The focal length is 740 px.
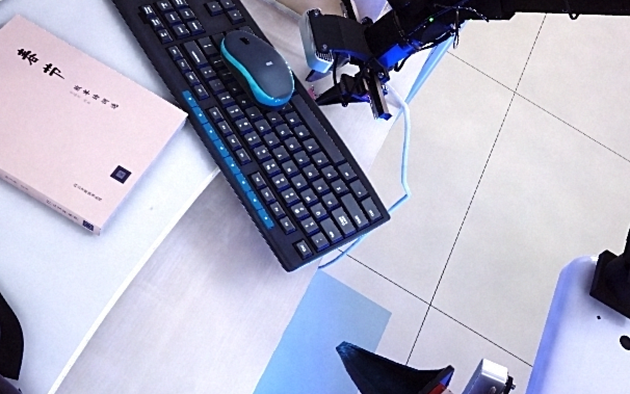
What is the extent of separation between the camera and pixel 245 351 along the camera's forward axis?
76.3 centimetres

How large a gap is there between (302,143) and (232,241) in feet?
0.433

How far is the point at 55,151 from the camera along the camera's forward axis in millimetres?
717

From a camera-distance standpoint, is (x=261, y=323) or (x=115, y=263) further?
(x=261, y=323)

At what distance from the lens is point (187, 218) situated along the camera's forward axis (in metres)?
0.816

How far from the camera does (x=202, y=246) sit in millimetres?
805

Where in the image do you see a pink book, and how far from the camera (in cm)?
[71,161], 71.7 cm

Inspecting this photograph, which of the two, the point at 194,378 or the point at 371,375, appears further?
the point at 194,378

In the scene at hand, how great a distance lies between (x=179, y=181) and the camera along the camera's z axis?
767mm

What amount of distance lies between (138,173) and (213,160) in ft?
0.294

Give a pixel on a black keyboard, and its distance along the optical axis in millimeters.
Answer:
(276, 155), 797 millimeters

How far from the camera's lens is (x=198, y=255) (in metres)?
0.798

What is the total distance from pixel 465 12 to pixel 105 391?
0.522 m

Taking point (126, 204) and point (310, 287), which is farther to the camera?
point (310, 287)

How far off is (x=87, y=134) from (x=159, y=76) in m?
0.124

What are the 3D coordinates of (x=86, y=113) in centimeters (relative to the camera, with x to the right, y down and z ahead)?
(-23.1, -8.4, 74.8)

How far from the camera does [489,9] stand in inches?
30.14

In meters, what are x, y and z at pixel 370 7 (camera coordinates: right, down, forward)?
(0.072, -0.245, 0.956)

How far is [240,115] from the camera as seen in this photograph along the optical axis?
80.7cm
